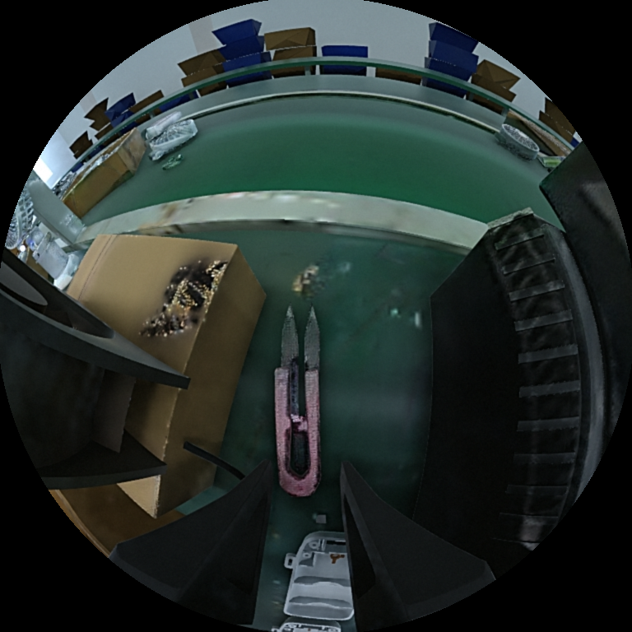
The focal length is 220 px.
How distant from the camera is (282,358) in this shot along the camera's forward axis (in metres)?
0.11

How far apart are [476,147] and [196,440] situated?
1.477ft

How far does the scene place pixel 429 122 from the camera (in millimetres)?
229

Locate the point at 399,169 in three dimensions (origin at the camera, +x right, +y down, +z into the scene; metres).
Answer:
(0.081, -0.143, 0.170)

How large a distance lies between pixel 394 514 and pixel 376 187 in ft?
0.67

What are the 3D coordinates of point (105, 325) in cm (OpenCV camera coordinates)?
(-10.0, 0.4, 7.0)

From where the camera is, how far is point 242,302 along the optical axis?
100 mm

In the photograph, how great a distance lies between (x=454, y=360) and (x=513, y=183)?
0.973 ft

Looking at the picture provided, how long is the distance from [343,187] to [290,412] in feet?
0.56

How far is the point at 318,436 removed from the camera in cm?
9.4

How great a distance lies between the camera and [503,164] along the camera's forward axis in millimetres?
188

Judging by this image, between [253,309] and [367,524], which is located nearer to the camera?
[367,524]

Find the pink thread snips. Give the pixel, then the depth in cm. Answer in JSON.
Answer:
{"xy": [285, 396], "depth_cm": 10.0}

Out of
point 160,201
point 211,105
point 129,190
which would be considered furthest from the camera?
point 211,105

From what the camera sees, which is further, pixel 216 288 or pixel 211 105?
pixel 211 105

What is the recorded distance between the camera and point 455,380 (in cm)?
7.9

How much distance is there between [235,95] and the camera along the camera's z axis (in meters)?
0.38

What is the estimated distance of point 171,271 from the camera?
0.08 meters
